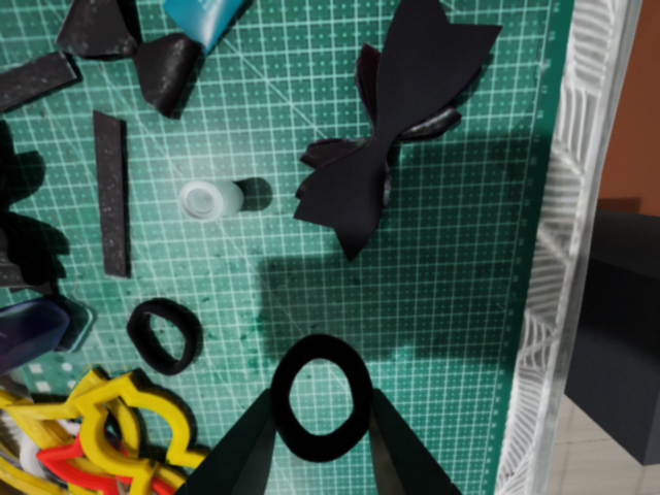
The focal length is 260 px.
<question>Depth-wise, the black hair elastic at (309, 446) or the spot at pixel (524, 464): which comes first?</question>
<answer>the black hair elastic at (309, 446)</answer>
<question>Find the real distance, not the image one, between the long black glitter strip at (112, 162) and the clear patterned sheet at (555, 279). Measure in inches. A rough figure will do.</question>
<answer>around 9in</answer>
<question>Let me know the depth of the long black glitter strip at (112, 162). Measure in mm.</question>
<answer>around 121mm</answer>
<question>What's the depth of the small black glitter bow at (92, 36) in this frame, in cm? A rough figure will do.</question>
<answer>around 10cm</answer>
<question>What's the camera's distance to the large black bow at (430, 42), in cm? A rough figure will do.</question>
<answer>around 9cm</answer>
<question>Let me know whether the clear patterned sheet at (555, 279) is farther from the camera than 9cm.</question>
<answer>yes</answer>
